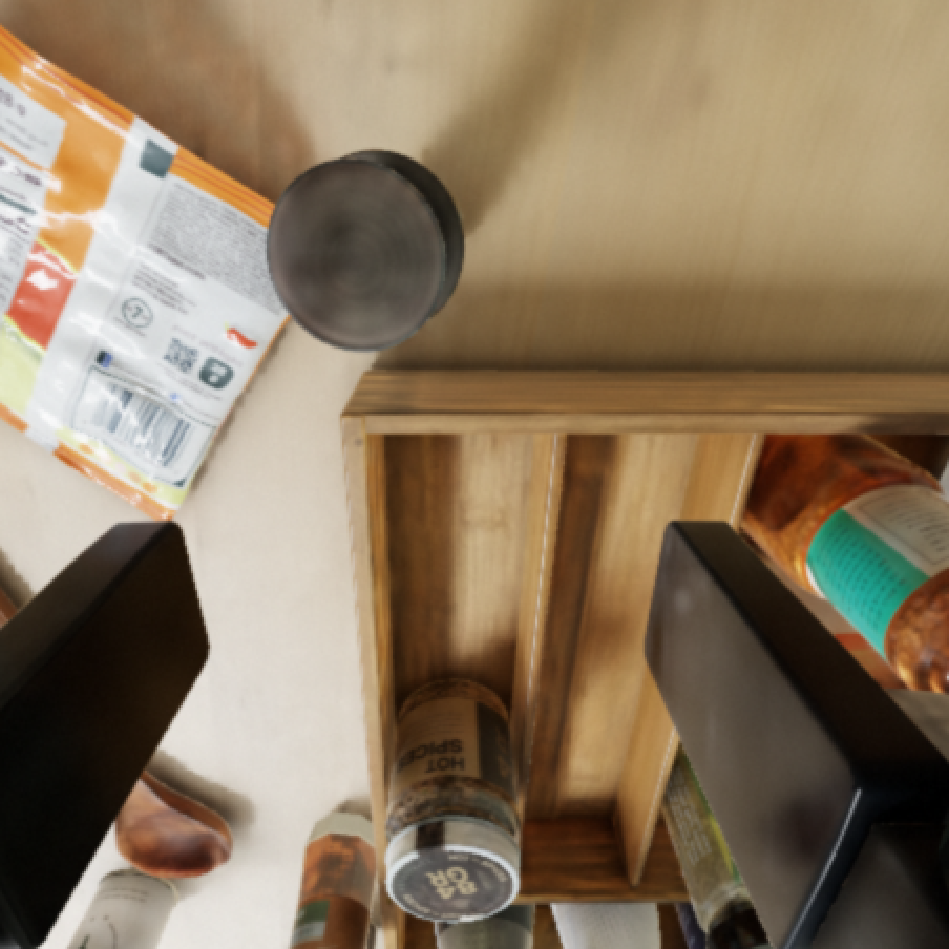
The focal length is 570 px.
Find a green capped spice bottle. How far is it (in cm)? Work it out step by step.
Position in the image: (336, 926)
Edges: (294, 921), (369, 931)
Span in pixels = √((369 − 294)² + (931 − 921)²) = 76 px
Physical span ≈ 3.9 cm
Distance from the camera = focal length × physical span / span in pixels = 570 × 3.9 / 76 = 29.2 cm
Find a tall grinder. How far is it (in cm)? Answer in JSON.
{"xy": [355, 263], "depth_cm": 6.3}
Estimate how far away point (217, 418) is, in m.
0.217
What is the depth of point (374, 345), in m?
0.067
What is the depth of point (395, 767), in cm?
25.4
